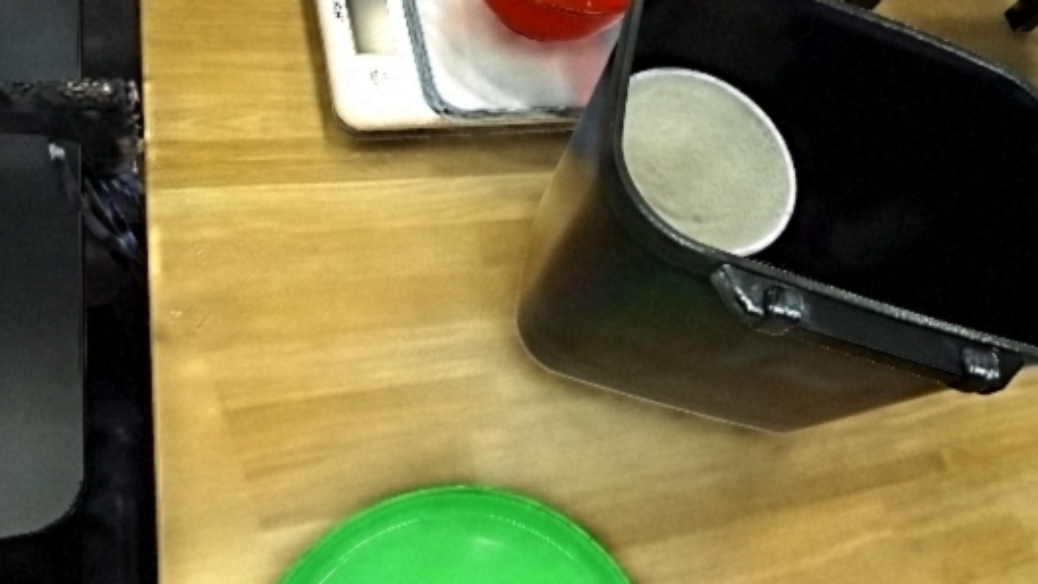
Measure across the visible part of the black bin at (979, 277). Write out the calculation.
Actual size ≈ 18.8 cm
Edge pixels: (764, 432), (909, 25)
Apparent size = sqrt((909 - 764)^2 + (432 - 25)^2) = 432 px
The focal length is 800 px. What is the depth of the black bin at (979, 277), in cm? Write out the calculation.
Distance = focal length * actual size / apparent size = 800 * 18.8 / 432 = 34.8 cm
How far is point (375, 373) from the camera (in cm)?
36.6
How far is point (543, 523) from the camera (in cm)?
34.9
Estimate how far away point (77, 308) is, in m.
0.340
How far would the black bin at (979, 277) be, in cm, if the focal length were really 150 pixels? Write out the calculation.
Distance = focal length * actual size / apparent size = 150 * 18.8 / 432 = 6.5 cm
